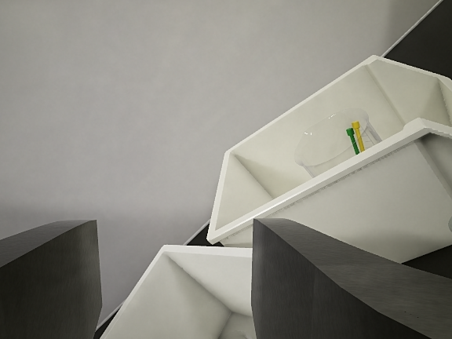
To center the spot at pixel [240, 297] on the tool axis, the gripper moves 40 millimeters to the right and 181 millimeters down.
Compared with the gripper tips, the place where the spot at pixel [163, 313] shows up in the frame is lower.
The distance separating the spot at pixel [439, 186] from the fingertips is 261 millimeters.
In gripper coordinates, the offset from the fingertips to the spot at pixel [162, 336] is 36 millimeters to the left, 223 millimeters down and 234 millimeters forward.
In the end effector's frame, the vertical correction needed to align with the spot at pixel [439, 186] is 49 millimeters down.
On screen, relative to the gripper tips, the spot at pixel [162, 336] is lower.
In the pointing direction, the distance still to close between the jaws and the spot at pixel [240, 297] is 238 millimeters.
